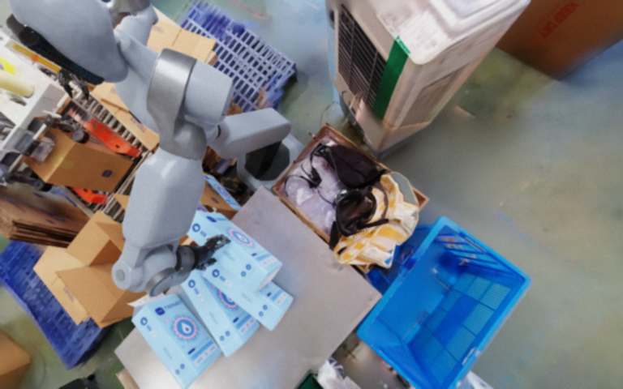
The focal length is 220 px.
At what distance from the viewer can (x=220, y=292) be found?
870 millimetres

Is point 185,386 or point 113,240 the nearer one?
point 185,386

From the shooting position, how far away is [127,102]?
27.20 inches

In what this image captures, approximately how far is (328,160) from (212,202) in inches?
23.18

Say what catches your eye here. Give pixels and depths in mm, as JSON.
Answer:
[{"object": "black accessory", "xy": [363, 214], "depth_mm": 761}, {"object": "open cardboard box", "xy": [302, 156], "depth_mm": 959}, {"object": "light blue tissue pack", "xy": [178, 327], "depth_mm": 884}]

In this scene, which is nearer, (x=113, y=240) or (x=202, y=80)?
(x=202, y=80)

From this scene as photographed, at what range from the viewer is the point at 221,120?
15.18 inches

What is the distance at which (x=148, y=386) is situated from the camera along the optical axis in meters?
0.971

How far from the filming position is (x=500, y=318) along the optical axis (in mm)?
1088

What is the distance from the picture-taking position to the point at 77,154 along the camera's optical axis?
1223mm

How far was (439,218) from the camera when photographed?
4.007 ft

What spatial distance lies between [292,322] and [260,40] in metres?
2.197

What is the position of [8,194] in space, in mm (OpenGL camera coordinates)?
(-1771, -2, -1282)

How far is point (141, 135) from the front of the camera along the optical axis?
1308mm

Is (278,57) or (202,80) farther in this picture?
(278,57)

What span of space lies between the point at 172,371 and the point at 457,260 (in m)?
1.747

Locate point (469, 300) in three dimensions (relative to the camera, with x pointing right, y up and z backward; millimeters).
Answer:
(958, -643, -1332)

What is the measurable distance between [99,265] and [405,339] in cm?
192.1
